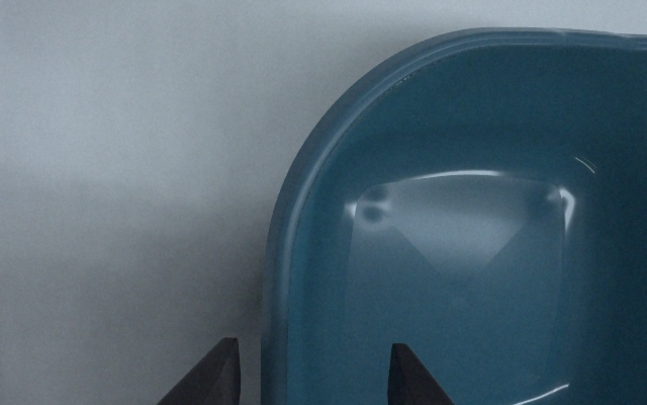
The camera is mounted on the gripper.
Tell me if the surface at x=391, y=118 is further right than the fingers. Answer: yes
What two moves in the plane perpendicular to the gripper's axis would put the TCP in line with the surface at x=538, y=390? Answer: 7.9 cm right, 6.9 cm down
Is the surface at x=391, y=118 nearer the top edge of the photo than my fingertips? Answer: yes
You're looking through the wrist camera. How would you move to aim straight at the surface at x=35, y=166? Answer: 7.4 cm left, 2.5 cm up
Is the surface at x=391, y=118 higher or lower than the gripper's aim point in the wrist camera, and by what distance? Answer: 3.8 cm up
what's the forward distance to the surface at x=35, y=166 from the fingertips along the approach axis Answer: 4.2 cm
